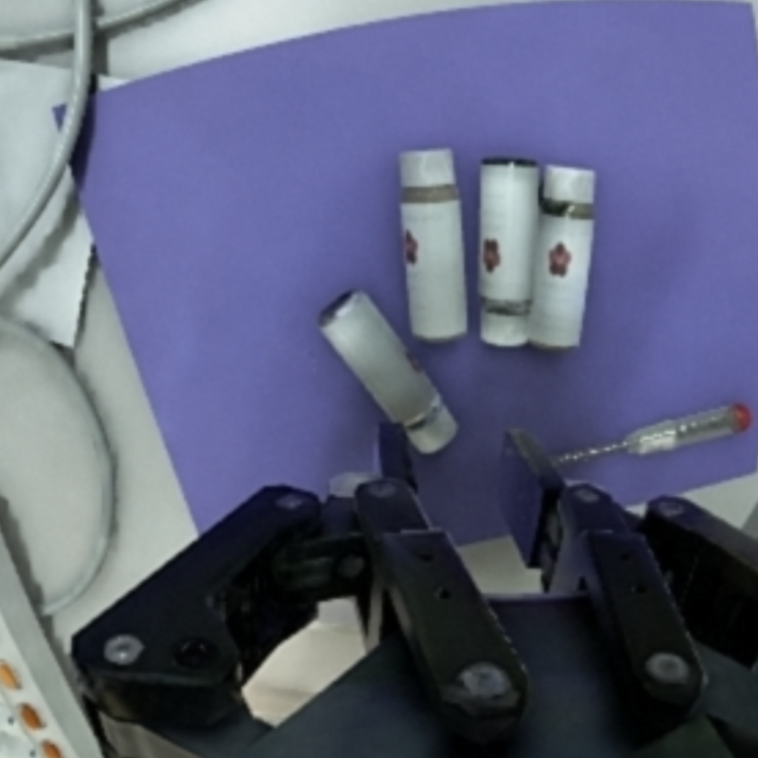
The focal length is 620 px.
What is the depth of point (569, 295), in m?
0.241
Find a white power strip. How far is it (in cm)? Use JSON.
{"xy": [12, 690], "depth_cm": 31.9}
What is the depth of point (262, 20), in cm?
21.2
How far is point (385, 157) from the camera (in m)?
0.239
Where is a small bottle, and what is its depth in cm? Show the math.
Location: (435, 265)
Edge pixels: (404, 248), (460, 244)
Size in pixels = sqrt((460 - 404)^2 + (248 - 244)^2) = 56 px
Real size ≈ 2.3 cm
Distance from the camera = focal length * real size / size in pixels = 620 * 2.3 / 56 = 25.5 cm
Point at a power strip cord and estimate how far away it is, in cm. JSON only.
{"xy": [81, 34], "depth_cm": 19.5}
